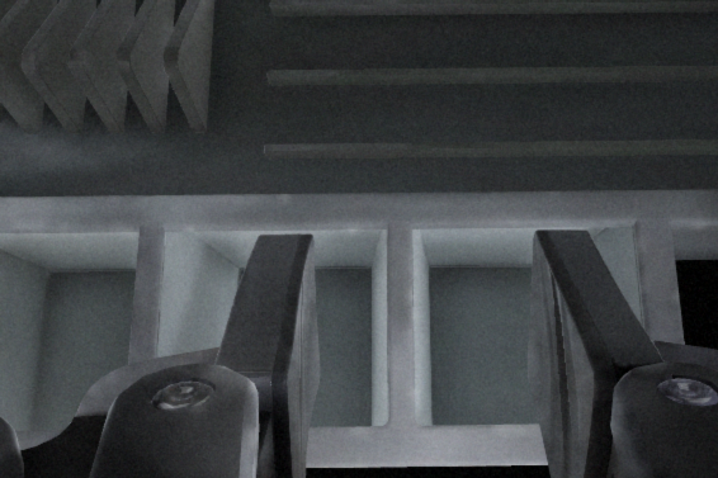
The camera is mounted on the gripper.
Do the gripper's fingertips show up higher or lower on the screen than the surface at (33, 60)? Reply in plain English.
The gripper's fingertips are lower in the shot.
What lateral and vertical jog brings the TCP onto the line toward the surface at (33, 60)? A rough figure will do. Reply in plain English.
Move 8 cm left and 1 cm up.
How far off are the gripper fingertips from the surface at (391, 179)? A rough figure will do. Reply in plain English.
I estimate 10 cm.
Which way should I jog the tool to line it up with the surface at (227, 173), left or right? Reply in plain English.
Left.
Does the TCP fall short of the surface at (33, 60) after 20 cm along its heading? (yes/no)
no
